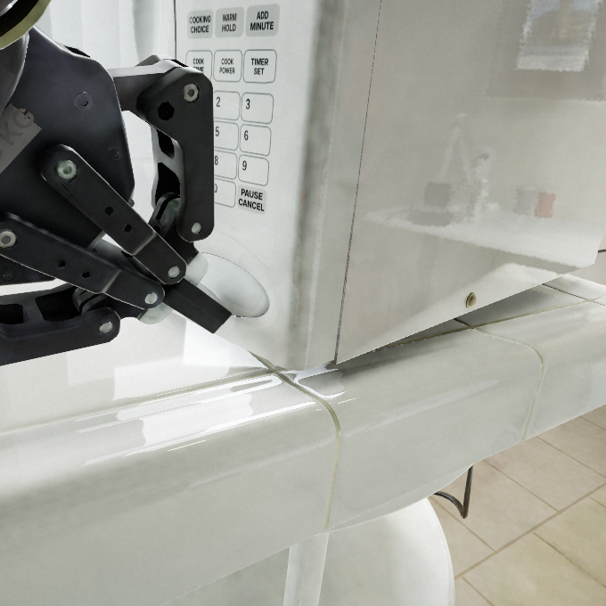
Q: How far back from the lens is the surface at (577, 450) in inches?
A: 73.0 in
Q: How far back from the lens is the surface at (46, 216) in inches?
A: 5.9 in
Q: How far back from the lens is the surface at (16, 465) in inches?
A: 6.7 in
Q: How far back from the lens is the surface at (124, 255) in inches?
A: 7.8 in
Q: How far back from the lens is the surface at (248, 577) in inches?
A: 20.0 in
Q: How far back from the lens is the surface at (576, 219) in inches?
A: 15.6 in
